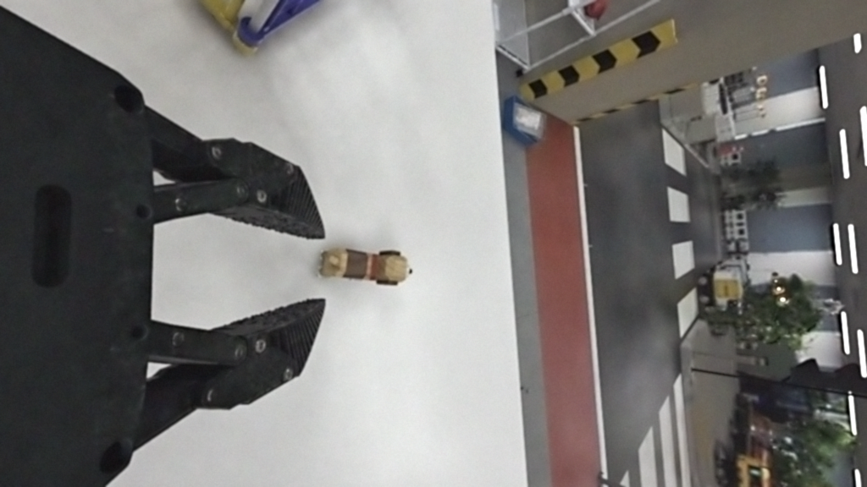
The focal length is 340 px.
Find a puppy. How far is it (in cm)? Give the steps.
Location: (382, 265)
Opposite edges: (324, 264), (412, 269)
Size in pixels = sqrt((412 - 324)**2 + (269 - 264)**2) = 88 px
True size ~ 6.7 cm
Depth = focal length * true size / size in pixels = 340 * 6.7 / 88 = 25.9 cm
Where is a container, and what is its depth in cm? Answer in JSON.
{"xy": [515, 122], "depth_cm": 197.7}
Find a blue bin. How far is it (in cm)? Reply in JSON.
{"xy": [510, 121], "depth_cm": 190.7}
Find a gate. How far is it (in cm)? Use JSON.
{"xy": [224, 13], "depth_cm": 20.5}
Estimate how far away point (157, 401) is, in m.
0.09
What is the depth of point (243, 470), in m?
0.21
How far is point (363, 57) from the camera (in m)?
0.29
